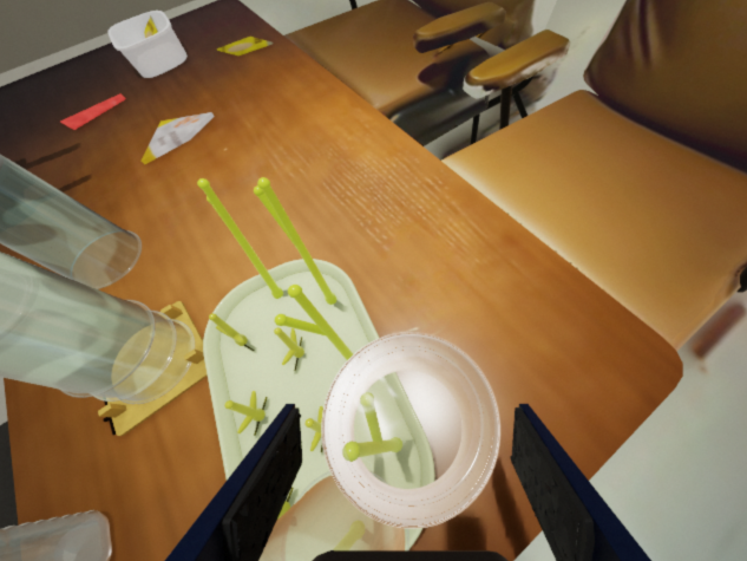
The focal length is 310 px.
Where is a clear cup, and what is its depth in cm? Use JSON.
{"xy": [74, 229], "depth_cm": 35.5}
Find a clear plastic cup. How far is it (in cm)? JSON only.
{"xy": [21, 331], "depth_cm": 21.1}
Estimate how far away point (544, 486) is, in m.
0.10
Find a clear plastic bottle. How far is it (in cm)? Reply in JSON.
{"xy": [32, 555], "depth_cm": 22.4}
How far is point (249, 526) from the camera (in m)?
0.08
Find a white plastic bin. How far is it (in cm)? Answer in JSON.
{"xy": [123, 36], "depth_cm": 64.4}
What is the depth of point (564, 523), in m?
0.09
